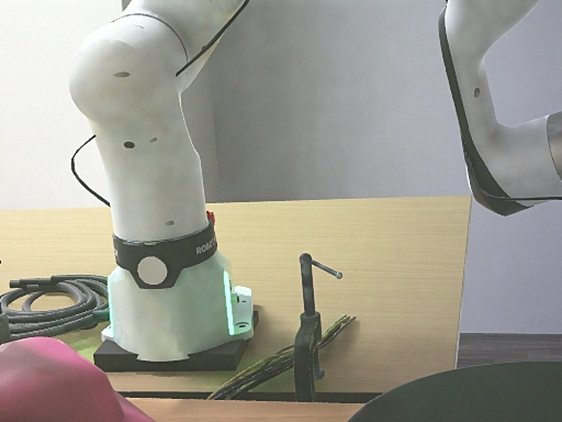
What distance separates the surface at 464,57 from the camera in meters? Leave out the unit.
1.24

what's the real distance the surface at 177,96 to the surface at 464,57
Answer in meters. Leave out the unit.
0.32

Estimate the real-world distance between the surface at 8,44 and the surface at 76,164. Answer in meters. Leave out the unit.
0.33

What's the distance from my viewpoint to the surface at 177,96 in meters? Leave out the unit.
1.22

